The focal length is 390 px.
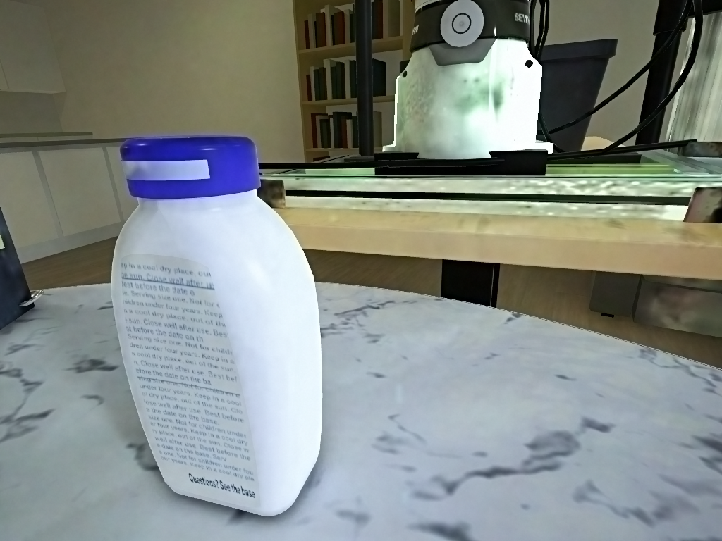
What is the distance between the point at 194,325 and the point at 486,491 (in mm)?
131

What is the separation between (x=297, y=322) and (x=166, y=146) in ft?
0.210

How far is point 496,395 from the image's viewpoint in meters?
0.214

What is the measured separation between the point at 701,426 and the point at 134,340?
25.4 cm

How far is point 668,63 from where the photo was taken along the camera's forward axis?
2.101 ft

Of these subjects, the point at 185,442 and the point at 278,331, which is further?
the point at 185,442

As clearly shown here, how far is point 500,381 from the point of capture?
0.741 feet

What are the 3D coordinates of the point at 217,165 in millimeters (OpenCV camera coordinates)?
(-41, -30, 111)

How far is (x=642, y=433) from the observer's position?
0.185 metres

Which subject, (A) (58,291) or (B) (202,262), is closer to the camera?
(B) (202,262)

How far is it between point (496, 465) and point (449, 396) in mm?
48

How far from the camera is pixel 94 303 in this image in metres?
0.354

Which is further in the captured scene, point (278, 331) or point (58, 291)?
point (58, 291)

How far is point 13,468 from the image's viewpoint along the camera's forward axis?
0.177 meters

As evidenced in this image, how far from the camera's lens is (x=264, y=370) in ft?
0.407

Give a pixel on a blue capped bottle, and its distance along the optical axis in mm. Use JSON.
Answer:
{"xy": [212, 271], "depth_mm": 113}

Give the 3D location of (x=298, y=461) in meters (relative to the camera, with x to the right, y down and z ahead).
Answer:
(-0.023, 0.072, 0.146)

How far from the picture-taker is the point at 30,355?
27.0cm
